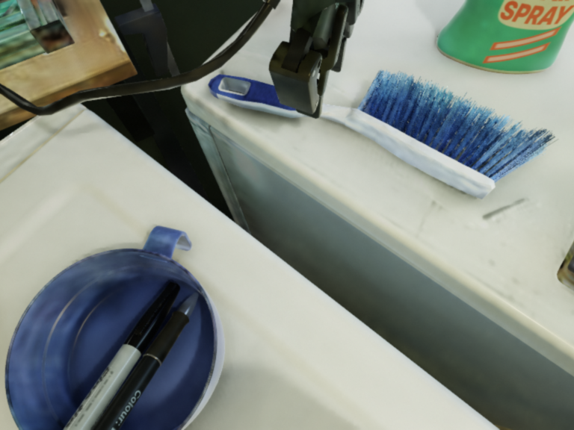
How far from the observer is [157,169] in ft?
0.987

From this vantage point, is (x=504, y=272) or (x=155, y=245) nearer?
(x=155, y=245)

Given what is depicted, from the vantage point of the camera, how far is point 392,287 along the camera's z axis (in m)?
0.486

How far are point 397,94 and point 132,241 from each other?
0.869 ft

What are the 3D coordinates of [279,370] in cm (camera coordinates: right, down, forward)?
(-0.5, 9.5, 25.0)

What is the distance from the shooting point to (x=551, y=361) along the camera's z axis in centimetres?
35.4

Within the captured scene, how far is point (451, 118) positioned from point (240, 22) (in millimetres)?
1546

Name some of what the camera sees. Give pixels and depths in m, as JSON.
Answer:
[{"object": "felt marker", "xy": [102, 390], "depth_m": 0.208}]

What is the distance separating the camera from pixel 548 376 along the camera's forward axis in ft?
1.268

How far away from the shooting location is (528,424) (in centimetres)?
58.7

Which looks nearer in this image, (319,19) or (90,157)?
(319,19)

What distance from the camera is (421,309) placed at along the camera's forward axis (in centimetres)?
48.0

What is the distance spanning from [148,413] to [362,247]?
0.886 feet

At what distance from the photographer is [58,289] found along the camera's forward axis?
0.233 metres

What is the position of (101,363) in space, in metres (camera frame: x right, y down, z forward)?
(-0.113, 0.090, 0.254)

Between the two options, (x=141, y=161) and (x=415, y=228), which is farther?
(x=415, y=228)

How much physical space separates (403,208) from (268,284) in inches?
6.53

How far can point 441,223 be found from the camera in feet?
1.194
